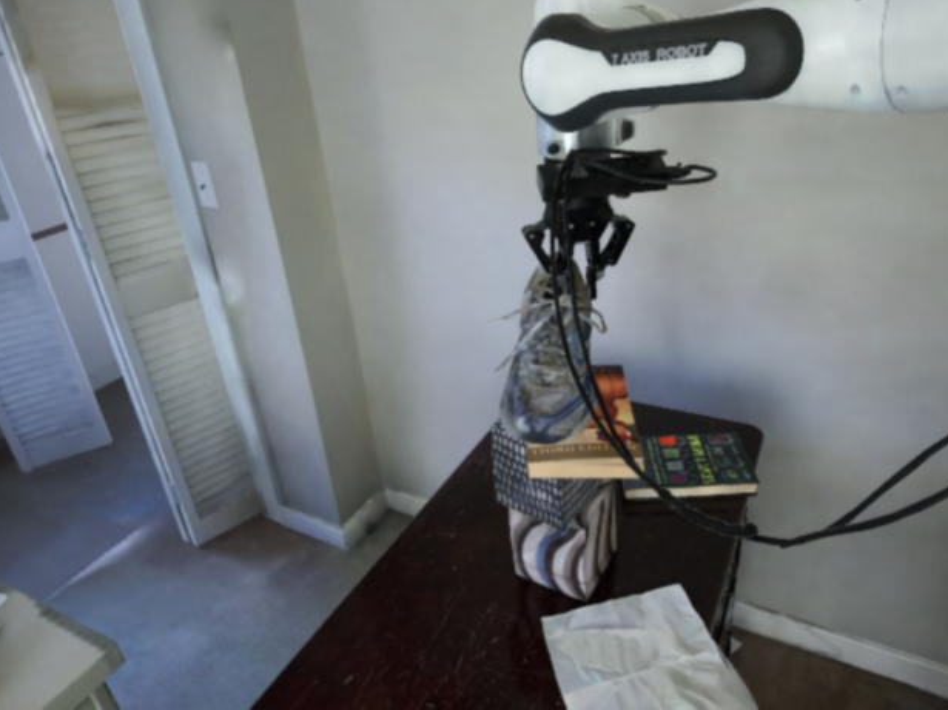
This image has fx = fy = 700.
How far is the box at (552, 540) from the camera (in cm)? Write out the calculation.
True span ~ 15.7 cm
Endpoints: (511, 542), (616, 538)
Span in pixels = sqrt((616 - 511)**2 + (542 - 538)**2) = 105 px
Distance from the camera = focal length * true span / span in pixels = 700 * 15.7 / 105 = 104.7 cm
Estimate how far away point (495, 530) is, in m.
1.093
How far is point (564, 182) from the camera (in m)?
0.678
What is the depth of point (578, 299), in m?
0.823
